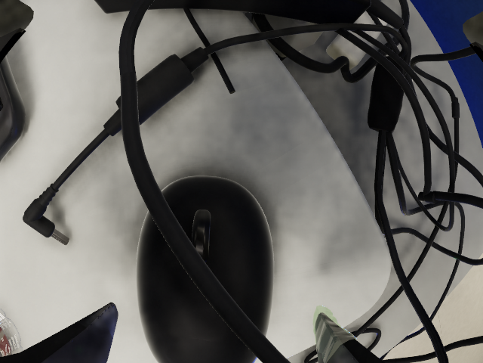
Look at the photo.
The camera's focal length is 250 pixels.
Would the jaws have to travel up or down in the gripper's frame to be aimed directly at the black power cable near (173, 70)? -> Shift up.
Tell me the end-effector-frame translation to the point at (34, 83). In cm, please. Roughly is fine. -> In the gripper's own frame, the offset from the fingertips to the point at (34, 83) is 11 cm left, 11 cm up and 4 cm forward.
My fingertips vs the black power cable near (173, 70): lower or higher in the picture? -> The fingertips are lower in the picture.
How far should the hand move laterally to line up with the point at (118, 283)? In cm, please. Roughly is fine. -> I'd say 5 cm left.
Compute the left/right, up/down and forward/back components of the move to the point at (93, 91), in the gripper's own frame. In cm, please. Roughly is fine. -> It's 6 cm left, 10 cm up and 4 cm forward.
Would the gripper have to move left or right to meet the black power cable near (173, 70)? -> Looks like left.
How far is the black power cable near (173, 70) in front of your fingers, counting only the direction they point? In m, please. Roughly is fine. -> The black power cable near (173, 70): 0.02 m.
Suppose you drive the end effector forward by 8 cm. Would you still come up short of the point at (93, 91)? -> No.
